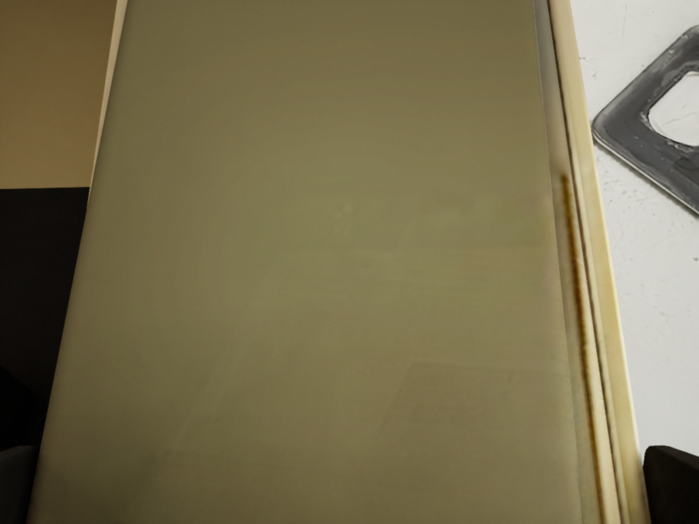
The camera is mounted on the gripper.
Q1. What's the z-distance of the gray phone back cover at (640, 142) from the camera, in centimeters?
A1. The depth is 30cm.

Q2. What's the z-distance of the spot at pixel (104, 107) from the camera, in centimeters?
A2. The depth is 13cm.

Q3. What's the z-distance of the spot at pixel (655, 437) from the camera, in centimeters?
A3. The depth is 25cm.

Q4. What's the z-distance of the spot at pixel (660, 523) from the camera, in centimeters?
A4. The depth is 10cm.

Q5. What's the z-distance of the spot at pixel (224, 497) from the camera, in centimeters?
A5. The depth is 10cm.

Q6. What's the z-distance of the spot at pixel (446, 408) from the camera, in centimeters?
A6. The depth is 10cm.

